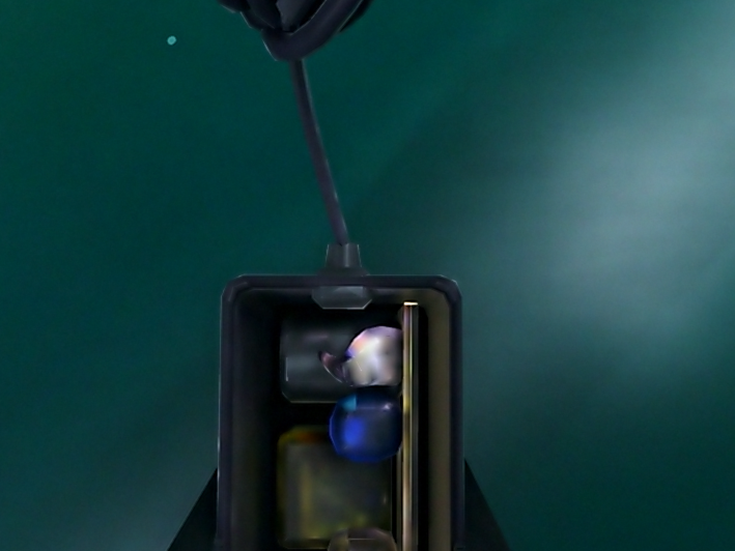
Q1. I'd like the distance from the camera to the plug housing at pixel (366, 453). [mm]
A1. 112 millimeters

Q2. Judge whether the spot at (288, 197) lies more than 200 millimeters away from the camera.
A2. No

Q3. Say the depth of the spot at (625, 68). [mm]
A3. 170 millimeters

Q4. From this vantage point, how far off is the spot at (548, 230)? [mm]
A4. 168 millimeters

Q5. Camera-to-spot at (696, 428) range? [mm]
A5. 165 millimeters

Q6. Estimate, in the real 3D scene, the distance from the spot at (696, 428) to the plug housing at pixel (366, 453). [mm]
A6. 77 millimeters

